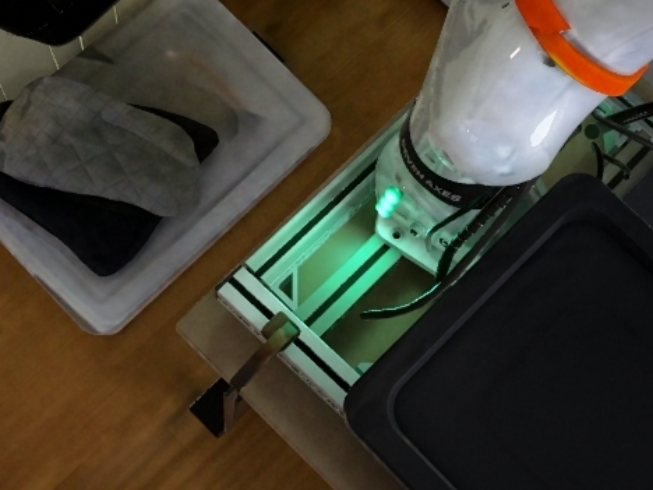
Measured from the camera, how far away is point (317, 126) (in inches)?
70.73

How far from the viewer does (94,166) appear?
1634 mm

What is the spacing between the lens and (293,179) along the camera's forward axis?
192.5cm

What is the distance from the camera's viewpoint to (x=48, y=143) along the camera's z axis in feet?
5.295

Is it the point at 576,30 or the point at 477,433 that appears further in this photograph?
the point at 477,433

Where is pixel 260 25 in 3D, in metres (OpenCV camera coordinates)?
(-0.133, -0.438, 2.011)

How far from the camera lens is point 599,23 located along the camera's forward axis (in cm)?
66.0

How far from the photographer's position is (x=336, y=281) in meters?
1.062

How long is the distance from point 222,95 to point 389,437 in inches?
40.82

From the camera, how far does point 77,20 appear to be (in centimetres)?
138.0

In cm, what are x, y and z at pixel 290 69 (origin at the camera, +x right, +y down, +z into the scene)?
(-7.0, -34.7, 198.7)

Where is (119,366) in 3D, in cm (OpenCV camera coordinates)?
(-36.5, 21.3, 179.3)

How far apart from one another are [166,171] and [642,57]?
110.0cm

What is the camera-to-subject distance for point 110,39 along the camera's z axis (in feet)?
5.912

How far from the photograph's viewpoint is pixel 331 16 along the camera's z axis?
203.3cm

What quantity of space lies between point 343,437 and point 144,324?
0.843m

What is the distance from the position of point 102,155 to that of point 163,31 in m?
0.312

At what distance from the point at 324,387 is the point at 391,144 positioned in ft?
0.869

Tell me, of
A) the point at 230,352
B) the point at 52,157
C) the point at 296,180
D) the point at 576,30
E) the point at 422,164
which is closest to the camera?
the point at 576,30

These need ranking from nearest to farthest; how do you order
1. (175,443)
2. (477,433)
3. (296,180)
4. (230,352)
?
(477,433) < (230,352) < (175,443) < (296,180)

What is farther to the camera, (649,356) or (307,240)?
(307,240)

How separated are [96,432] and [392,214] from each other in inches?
35.42

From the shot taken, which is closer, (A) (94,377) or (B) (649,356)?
(B) (649,356)
